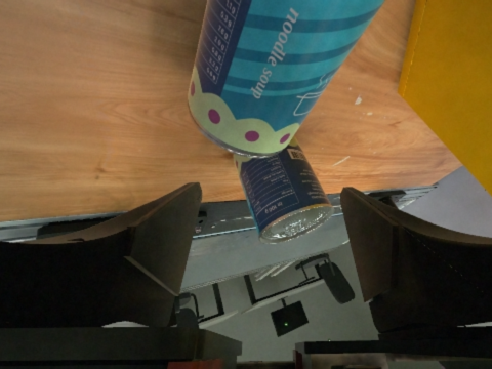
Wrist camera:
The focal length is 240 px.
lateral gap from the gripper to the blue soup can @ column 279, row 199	right 0.7cm
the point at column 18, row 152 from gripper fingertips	21.6cm
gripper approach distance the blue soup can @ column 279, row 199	3.5cm
